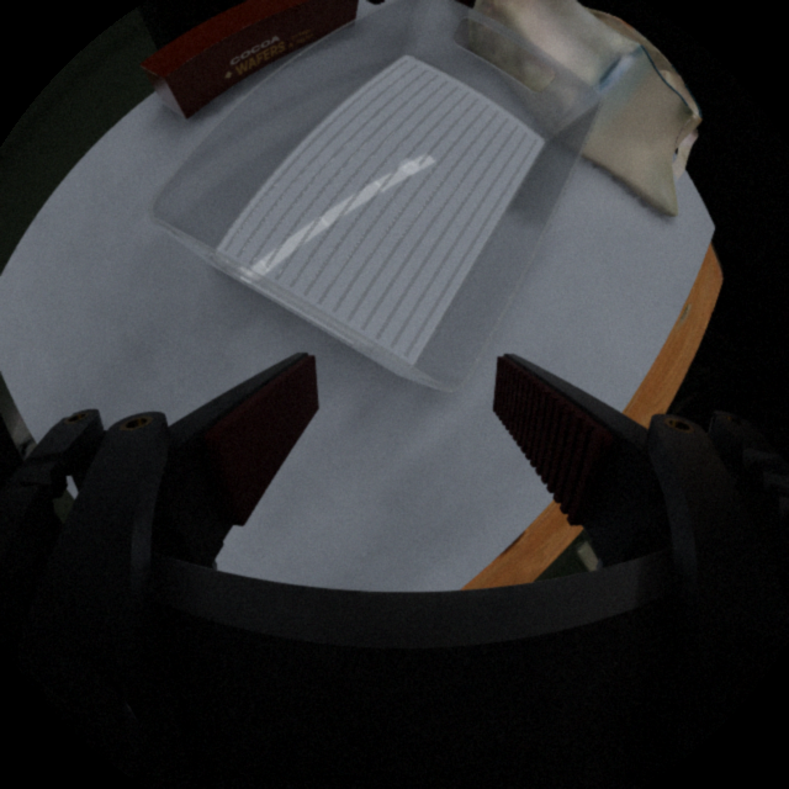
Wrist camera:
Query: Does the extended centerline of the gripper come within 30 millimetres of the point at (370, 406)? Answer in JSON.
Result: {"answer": false}
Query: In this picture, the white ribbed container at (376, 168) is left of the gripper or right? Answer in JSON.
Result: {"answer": "left"}
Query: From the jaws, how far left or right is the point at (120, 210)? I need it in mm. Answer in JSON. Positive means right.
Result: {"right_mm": -205}
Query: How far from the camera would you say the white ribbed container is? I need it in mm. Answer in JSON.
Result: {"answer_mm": 174}
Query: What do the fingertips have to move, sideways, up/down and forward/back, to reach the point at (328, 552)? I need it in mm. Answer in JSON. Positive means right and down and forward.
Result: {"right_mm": -51, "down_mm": 135, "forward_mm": 37}
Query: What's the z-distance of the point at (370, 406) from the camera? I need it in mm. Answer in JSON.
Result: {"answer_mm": 196}
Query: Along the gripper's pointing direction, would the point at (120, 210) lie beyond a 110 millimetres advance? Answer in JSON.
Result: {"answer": false}
